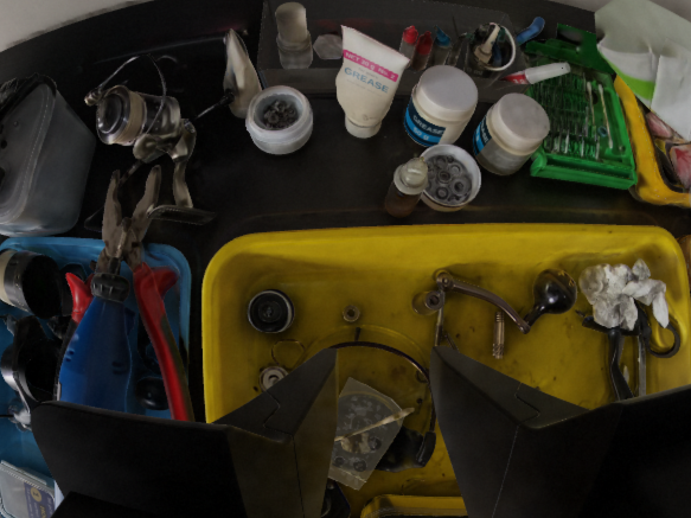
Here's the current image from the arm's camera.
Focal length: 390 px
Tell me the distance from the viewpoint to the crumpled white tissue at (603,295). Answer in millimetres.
244mm.
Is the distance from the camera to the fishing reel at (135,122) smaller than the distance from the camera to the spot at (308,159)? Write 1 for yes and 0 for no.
1
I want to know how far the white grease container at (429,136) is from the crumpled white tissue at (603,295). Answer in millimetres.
178mm.
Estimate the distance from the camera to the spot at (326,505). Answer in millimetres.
225mm.
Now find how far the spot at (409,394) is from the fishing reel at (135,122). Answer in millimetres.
254mm.
